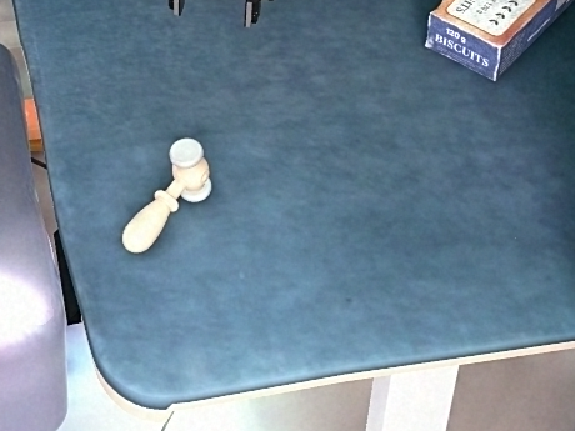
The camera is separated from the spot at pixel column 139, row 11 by 2.1 meters.
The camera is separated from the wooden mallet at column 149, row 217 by 1.8 meters.
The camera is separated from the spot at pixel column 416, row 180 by 1.9 meters.
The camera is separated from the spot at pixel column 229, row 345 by 1.7 meters.
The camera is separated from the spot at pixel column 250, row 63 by 2.0 meters.
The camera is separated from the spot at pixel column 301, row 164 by 1.9 meters.
